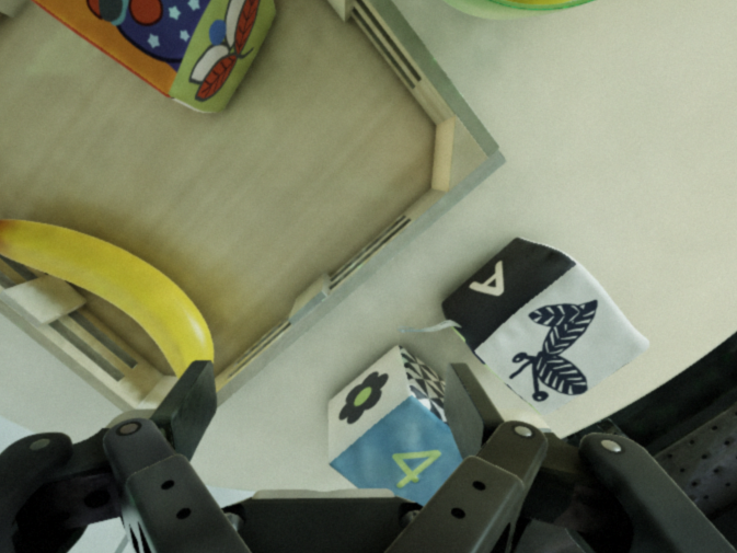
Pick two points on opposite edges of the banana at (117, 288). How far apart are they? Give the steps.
Real span ≈ 15.4 cm
Edge pixels: (18, 220), (213, 355)
Span in the image = √((213 − 18)² + (355 − 220)²) = 237 px
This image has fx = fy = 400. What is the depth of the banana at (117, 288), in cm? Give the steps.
Depth = focal length × real span ÷ span in the image = 400 × 15.4 ÷ 237 = 26.0 cm
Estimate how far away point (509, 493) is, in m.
0.077
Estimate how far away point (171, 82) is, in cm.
19.1
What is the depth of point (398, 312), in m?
0.314
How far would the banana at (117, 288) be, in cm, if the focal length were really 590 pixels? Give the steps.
Depth = focal length × real span ÷ span in the image = 590 × 15.4 ÷ 237 = 38.3 cm
